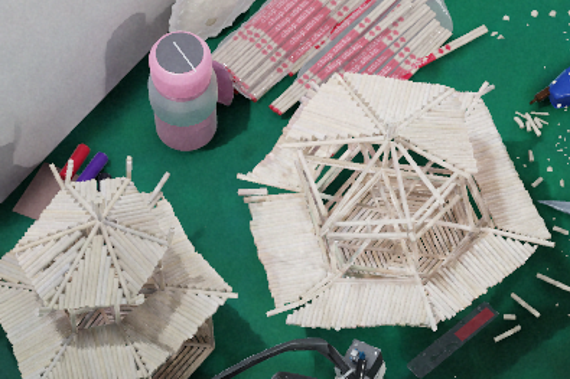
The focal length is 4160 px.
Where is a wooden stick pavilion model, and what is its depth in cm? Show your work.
Position in the image: (290, 265)
Opposite edges: (252, 234), (515, 171)
Apparent span = sqrt((515 - 252)**2 + (234 - 171)**2) = 270 px
Real span ~ 27.3 cm
Depth = focal length * real span / apparent span = 4160 * 27.3 / 270 = 420.6 cm
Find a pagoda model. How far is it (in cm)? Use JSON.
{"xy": [169, 314], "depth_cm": 410.6}
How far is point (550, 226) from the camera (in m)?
4.305
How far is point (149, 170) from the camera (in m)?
4.329
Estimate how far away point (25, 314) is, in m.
4.105
